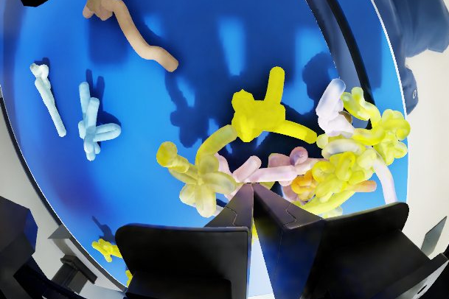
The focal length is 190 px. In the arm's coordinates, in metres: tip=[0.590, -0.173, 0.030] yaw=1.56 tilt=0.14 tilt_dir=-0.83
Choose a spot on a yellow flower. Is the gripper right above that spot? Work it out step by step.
Yellow flower: at (111, 250)
Spot straight below the gripper: (250, 184)
Error right in the image: about -0.141 m
Error up in the image: about -0.093 m
Image right, in the arm's axes = (cos(yaw), sin(yaw)) = (cos(1.56), sin(1.56)) = (0.011, 1.000)
Image up, in the arm's axes = (-sin(yaw), cos(yaw)) = (-1.000, 0.011)
Move = error right * image right + error up * image up = -0.141 * (0.011, 1.000) + (-0.093) * (-1.000, 0.011) = (0.091, -0.142) m
Goal = tip + move = (0.590, -0.173) + (0.091, -0.142) = (0.681, -0.315) m
Distance to move = sqrt(0.091^2 + (-0.142)^2) = 0.169 m
Lined up (within 0.02 m)? 0.169 >= 0.02, so no
